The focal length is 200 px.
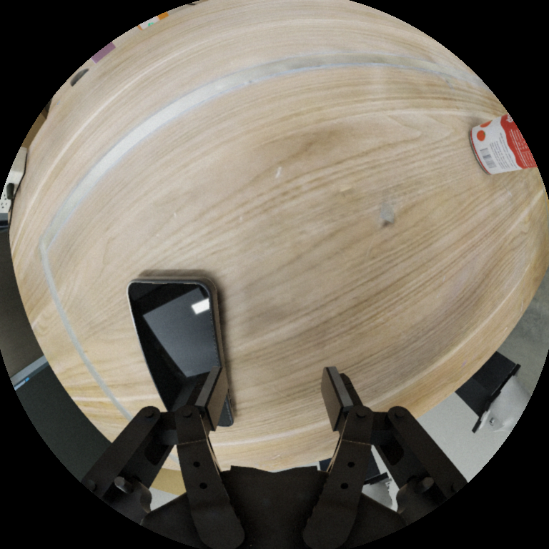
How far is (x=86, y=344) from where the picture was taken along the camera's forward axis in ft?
0.52

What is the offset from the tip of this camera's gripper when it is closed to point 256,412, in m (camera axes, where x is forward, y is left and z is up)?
(0.058, 0.018, -0.078)

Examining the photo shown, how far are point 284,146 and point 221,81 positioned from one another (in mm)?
94

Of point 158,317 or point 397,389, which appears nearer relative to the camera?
point 158,317

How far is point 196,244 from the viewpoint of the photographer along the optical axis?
0.449ft

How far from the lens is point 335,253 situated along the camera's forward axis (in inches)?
5.45

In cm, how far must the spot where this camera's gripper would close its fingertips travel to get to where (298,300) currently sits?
6.1

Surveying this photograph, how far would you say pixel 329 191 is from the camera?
13.0 cm

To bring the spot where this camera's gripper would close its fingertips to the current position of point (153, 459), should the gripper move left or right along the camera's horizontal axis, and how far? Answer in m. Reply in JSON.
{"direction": "left", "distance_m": 0.056}

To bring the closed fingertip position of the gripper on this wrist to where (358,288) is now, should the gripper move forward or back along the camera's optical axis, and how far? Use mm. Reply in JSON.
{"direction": "forward", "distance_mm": 32}

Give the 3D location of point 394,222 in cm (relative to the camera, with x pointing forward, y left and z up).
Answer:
(13.4, -9.7, 4.2)

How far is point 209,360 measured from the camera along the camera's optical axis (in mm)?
141

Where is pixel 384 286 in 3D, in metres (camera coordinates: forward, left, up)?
(0.143, -0.090, -0.010)

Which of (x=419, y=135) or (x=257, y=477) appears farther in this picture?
(x=419, y=135)

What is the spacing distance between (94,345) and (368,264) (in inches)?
12.28

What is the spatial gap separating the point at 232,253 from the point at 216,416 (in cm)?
10.7

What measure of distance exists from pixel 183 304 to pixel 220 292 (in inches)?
1.17

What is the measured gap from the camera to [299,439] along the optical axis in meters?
0.18

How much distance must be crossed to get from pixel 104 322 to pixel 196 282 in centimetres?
14.1

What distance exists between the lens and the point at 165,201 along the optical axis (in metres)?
0.13

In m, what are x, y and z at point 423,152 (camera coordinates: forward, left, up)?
(0.120, -0.139, 0.113)

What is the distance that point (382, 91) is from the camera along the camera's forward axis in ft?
0.35

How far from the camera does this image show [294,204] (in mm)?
132

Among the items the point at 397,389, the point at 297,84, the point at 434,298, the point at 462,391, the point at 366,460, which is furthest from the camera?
the point at 462,391

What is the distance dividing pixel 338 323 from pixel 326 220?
8.1 centimetres

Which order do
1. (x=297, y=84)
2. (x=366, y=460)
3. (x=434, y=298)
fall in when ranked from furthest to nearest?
(x=434, y=298), (x=297, y=84), (x=366, y=460)

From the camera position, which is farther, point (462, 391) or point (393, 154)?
point (462, 391)
